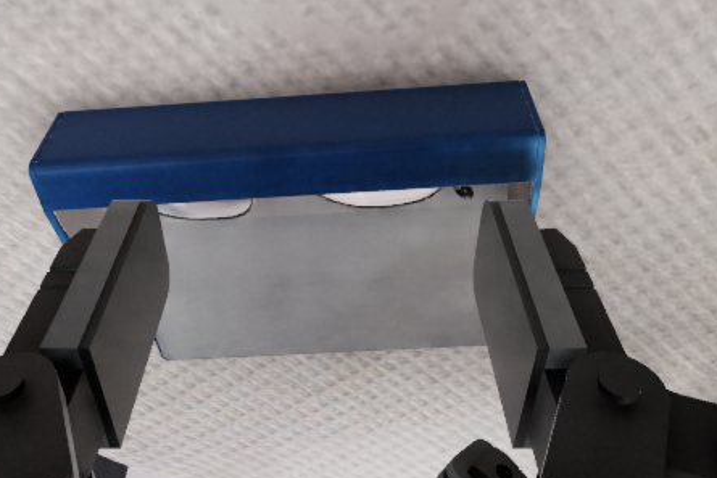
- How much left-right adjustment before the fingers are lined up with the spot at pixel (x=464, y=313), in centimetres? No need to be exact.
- Right by 6 centimetres.
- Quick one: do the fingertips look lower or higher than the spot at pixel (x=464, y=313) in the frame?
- Higher.
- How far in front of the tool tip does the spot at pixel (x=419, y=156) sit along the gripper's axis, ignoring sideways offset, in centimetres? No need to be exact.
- 8 centimetres.
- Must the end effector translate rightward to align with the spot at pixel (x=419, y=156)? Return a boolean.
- True
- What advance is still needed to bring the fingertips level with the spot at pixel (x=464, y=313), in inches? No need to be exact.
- 5 inches.
